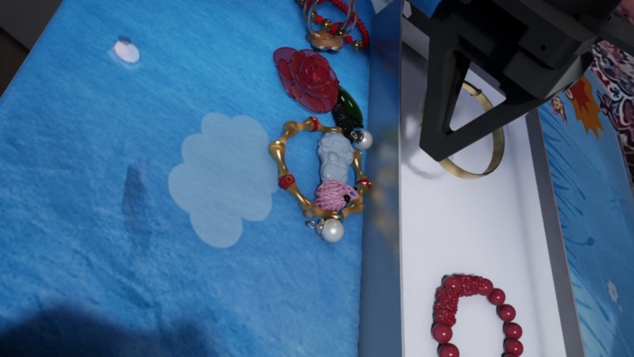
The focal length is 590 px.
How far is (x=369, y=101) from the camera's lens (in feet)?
1.373

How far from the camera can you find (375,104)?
0.410m

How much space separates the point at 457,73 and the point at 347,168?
0.088m

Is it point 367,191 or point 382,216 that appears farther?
point 367,191

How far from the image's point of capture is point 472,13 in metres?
0.264

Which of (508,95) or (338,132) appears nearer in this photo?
(508,95)

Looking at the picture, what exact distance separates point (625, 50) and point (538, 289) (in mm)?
255

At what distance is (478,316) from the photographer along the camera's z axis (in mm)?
393

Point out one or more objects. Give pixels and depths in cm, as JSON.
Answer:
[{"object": "pearl pendant", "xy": [332, 235], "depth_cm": 32.5}, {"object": "gold bangle", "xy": [498, 134], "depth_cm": 35.5}, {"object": "red rose", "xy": [301, 74], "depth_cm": 36.5}, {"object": "gold bracelet", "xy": [288, 131], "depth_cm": 34.4}, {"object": "pale carved pendant", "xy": [332, 173], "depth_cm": 34.6}, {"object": "rose gold flower ornament", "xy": [324, 43], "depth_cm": 40.1}]

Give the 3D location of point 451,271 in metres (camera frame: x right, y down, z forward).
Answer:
(0.090, 0.062, 0.395)

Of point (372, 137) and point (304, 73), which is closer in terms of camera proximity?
point (304, 73)

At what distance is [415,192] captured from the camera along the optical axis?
0.407 meters

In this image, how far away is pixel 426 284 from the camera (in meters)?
0.372

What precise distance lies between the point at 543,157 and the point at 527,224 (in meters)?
0.062

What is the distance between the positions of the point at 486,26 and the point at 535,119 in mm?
293

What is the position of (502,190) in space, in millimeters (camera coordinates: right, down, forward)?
(154, 10, 490)

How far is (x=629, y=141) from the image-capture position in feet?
3.326

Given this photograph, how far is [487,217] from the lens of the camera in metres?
0.456
